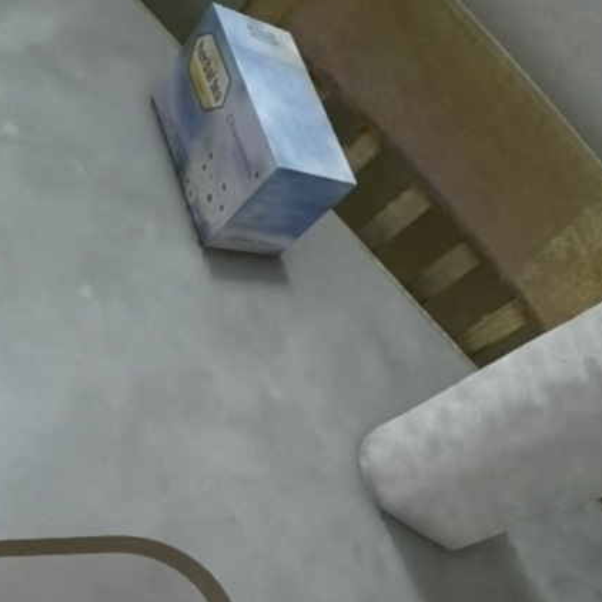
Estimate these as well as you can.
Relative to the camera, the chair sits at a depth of 54.1 centimetres.
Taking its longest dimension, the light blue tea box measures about 14.8 centimetres.
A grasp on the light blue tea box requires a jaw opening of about 10.0 centimetres.
